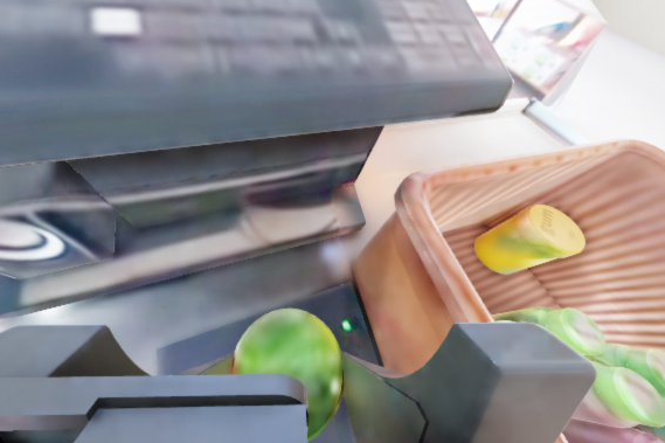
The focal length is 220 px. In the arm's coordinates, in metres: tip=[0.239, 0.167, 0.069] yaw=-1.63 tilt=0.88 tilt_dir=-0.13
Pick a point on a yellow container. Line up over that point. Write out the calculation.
Yellow container: at (496, 244)
Going straight down, the gripper lands at: (285, 357)
Error right in the image ≈ 0.283 m
Error up in the image ≈ 0.125 m
Image right, in the arm's axes = (cos(yaw), sin(yaw)) = (cos(-1.63), sin(-1.63)) = (-0.059, -0.998)
Image up, in the arm's axes = (-sin(yaw), cos(yaw)) = (0.998, -0.059)
Move = error right · image right + error up · image up = 0.283 · (-0.059, -0.998) + 0.125 · (0.998, -0.059) = (0.108, -0.290) m
New position = tip + move = (0.239, 0.167) + (0.108, -0.290) = (0.347, -0.123) m
Length of the move = √(0.108² + (-0.290)²) = 0.309 m
Lined up already (within 0.02 m)? 0.309 ≥ 0.02, so no
